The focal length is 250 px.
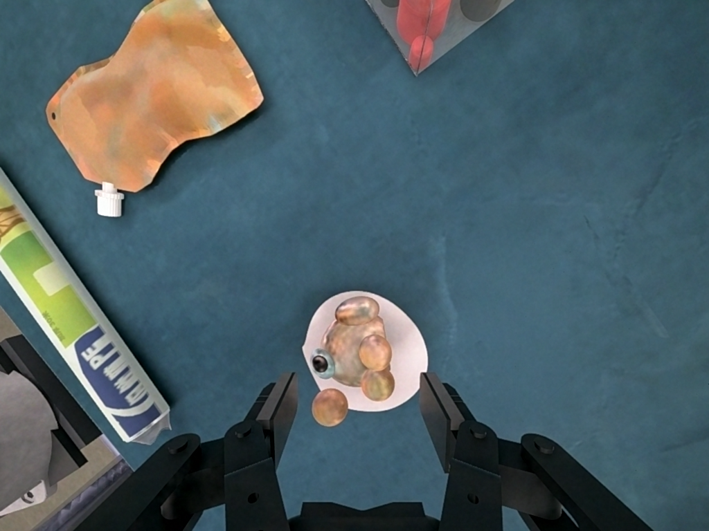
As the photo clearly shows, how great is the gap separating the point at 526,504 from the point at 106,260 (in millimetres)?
340

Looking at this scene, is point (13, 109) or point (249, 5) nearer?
point (249, 5)

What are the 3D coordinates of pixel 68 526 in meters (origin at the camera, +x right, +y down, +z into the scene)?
(-0.375, 0.342, 0.333)

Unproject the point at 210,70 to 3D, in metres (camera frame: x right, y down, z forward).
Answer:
(-0.103, -0.140, 0.183)

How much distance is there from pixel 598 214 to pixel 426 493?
28.5 centimetres

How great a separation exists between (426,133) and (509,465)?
20.9 cm

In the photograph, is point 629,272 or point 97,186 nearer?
point 629,272

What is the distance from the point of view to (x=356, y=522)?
6.0 cm

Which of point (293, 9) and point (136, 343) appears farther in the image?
point (136, 343)

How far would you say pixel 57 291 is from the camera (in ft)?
0.71

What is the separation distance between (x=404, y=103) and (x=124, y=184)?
0.797 ft

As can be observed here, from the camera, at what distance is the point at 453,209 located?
207 mm

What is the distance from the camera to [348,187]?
0.21 metres

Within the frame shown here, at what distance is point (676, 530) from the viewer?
0.728 ft

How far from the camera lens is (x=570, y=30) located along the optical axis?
18.5 cm

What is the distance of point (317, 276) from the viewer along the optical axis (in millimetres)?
224

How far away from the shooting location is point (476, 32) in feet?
0.63

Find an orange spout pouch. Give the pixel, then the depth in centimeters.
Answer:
[169, 59], 17.4 centimeters
